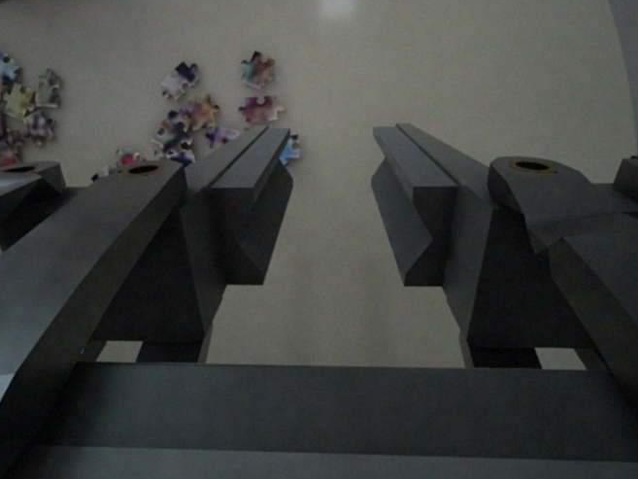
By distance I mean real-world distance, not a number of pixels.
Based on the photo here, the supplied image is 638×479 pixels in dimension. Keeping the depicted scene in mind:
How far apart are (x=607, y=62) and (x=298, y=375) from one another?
0.807 ft

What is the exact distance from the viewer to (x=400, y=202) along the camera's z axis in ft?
0.256

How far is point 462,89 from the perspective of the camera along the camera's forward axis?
0.172 meters

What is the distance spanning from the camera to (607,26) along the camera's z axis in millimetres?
162

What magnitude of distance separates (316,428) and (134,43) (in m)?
0.240

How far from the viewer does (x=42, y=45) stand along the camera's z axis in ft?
0.603

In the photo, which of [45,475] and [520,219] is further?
[520,219]

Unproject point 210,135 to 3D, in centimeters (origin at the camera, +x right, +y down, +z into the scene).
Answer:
(-6.6, -6.6, 18.3)

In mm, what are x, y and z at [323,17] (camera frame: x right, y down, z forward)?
(3, -137, 170)

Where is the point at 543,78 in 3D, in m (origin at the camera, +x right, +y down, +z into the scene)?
(0.130, -0.096, 0.169)

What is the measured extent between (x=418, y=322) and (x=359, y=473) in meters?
0.190

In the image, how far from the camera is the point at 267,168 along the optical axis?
6.6 cm

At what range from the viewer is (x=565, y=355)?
193 mm

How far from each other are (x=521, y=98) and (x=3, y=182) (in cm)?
22.0

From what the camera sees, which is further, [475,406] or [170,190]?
[170,190]

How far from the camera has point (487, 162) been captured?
0.585ft

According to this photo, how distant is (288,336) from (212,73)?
0.168 m

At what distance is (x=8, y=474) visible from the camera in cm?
1.8

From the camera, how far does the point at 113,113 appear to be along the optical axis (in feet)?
0.617

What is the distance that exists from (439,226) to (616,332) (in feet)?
0.123

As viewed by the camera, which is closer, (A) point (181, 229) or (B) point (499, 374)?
(B) point (499, 374)
